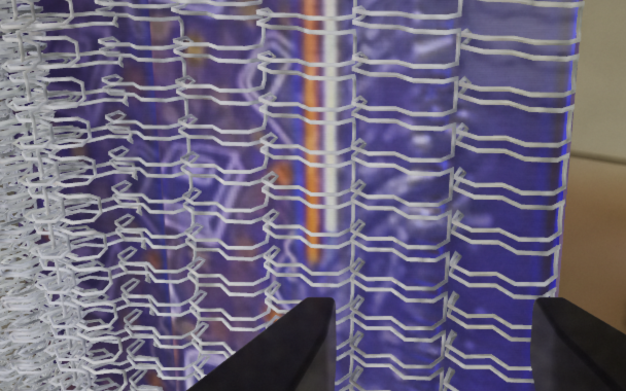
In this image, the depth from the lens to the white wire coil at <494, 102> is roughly 122 mm.
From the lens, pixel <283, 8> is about 146 mm away.
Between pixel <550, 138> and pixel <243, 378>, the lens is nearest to pixel <243, 378>.
